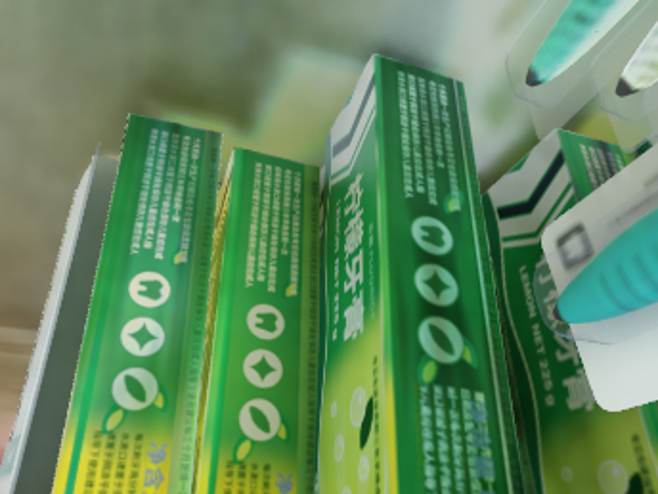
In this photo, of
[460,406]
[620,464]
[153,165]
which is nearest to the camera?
[460,406]

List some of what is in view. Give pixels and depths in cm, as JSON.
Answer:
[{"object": "green box", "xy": [417, 385], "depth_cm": 15.3}]

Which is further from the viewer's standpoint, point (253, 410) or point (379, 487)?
point (253, 410)

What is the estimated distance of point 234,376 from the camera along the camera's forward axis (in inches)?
7.41

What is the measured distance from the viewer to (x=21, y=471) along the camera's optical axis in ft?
0.631

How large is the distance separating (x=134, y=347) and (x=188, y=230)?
0.053m

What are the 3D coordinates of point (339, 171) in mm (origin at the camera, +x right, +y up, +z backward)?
(3, 32, -231)

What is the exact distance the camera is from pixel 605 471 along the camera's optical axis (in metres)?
0.186

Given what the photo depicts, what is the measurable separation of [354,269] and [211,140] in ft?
0.320

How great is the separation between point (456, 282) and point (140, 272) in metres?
0.114

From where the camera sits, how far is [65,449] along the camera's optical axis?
0.511 ft

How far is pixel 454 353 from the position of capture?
6.42 inches

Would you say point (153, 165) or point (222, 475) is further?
point (153, 165)

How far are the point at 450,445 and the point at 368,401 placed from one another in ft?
0.082

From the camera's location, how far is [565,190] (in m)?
0.230

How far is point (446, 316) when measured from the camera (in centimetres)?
16.9

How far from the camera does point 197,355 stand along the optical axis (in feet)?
0.613

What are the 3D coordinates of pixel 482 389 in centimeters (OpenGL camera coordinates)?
(4.5, -4.2, -16.0)
